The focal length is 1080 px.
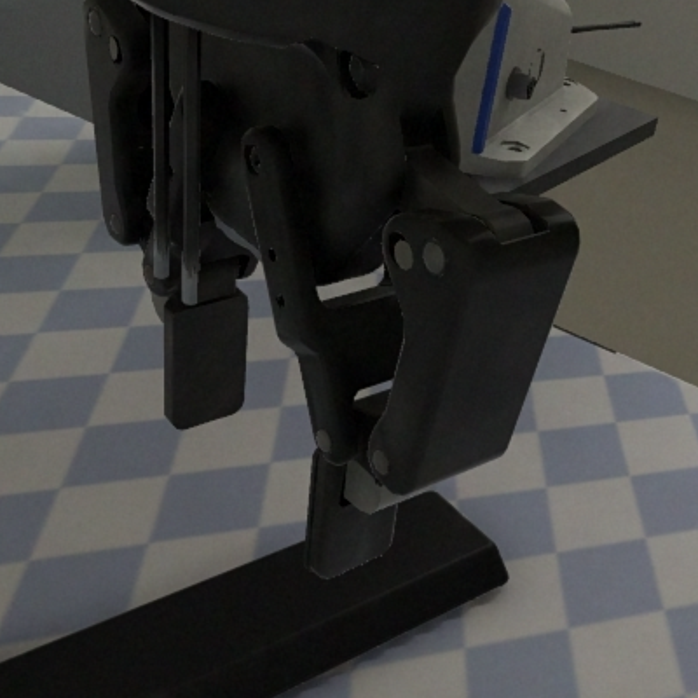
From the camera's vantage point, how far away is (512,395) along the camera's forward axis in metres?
0.206

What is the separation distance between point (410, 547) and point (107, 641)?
0.294 feet

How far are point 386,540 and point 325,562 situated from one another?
0.018 m

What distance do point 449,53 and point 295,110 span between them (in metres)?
0.032

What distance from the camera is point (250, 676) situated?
0.275m

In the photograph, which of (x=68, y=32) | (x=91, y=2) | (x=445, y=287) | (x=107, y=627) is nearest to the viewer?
(x=445, y=287)

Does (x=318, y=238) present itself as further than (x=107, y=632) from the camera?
No

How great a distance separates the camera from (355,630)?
0.957 ft

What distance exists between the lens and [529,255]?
18.1 cm

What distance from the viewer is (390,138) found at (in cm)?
19.2

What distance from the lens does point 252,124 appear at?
0.222 meters

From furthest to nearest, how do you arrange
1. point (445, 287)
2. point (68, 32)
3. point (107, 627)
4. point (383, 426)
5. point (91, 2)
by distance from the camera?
point (68, 32) → point (107, 627) → point (91, 2) → point (383, 426) → point (445, 287)

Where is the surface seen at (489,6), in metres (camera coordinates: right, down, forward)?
(0.026, -0.062, 0.198)

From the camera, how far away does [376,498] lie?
226 millimetres

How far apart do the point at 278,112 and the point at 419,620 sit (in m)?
0.155

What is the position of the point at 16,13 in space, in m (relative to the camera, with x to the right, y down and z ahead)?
(-0.555, -0.563, 1.940)

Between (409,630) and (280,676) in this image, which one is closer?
(280,676)

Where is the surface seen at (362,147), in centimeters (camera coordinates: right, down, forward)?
(0.3, -3.5, 19.3)

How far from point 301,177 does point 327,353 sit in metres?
0.034

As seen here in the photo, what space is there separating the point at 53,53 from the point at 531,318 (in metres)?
1.985

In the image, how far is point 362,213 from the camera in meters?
0.201

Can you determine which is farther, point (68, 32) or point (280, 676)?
point (68, 32)

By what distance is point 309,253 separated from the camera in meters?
0.213
